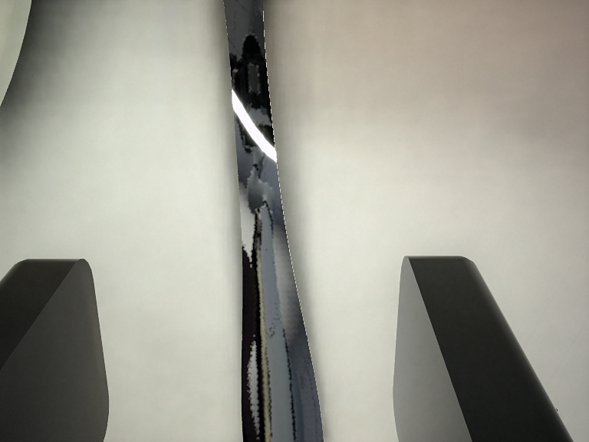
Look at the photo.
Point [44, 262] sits 0.063 m from the camera.
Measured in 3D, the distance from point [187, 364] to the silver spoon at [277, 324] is 0.024 m.
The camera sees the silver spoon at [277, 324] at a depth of 0.138 m.
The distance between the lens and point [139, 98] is 0.122 m.
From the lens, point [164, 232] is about 0.133 m away.
